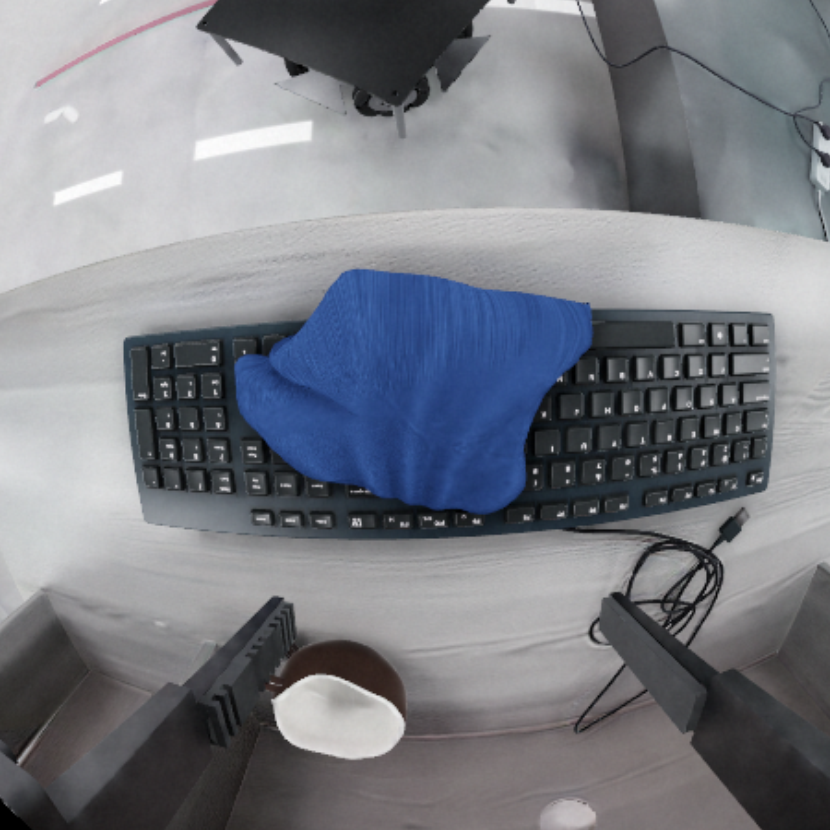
how much distance between gripper fingers and the blue cloth @ (x=379, y=401)
(in inches) Just the number.
4.8
Is pixel (x=382, y=447) within 1 inch of the gripper's line of approach?
no
Sideways and up-down adjustment to point the claw at the dark brown mug @ (x=356, y=720)? (in inches) Just the number. Positive means left and up.
(+2.7, -8.2)
so is pixel (x=664, y=502) left of the tool tip or what
no
To point the jaws dead-on at pixel (x=764, y=452), how much should they move horizontally and vertically in the gripper's own frame? (in inches) Just the number. Positive means left and up.
(-9.0, +1.1)
Tell me the along-axis distance from the gripper's tips to the dark brown mug @ (x=356, y=720). (in inches) Just the number.
7.1
